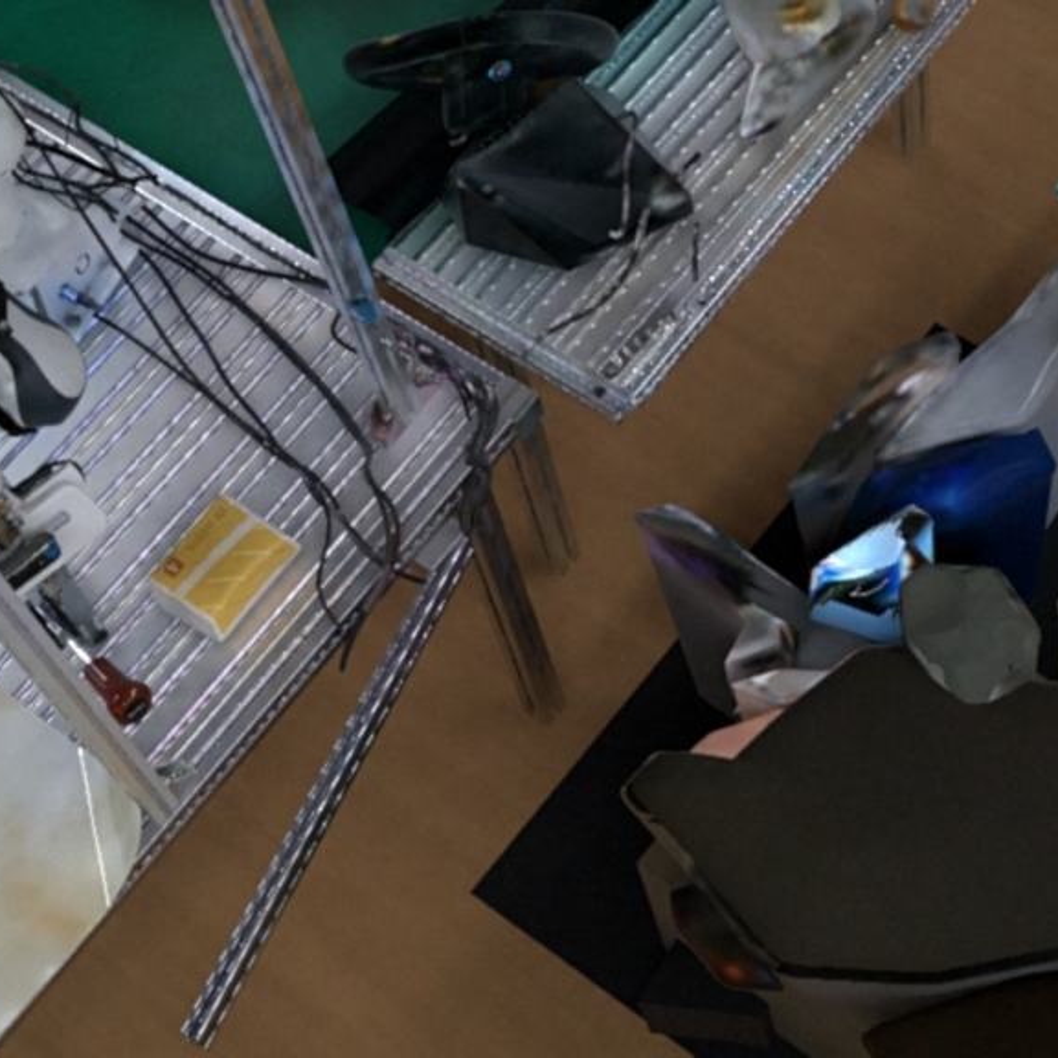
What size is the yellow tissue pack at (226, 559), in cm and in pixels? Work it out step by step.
Physical span: about 13.1 cm
Endpoints: (178, 618), (262, 518)
Span in the image = sqrt((262 - 178)^2 + (618 - 518)^2) = 131 px
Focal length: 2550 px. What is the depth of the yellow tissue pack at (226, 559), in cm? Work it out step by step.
Depth = focal length * physical span / span in the image = 2550 * 13.1 / 131 = 255.0 cm
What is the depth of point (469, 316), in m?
2.729
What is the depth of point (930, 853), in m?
2.530
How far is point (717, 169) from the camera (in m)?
2.771
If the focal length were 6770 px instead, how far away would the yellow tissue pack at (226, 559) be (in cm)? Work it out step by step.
Depth = focal length * physical span / span in the image = 6770 * 13.1 / 131 = 677.0 cm
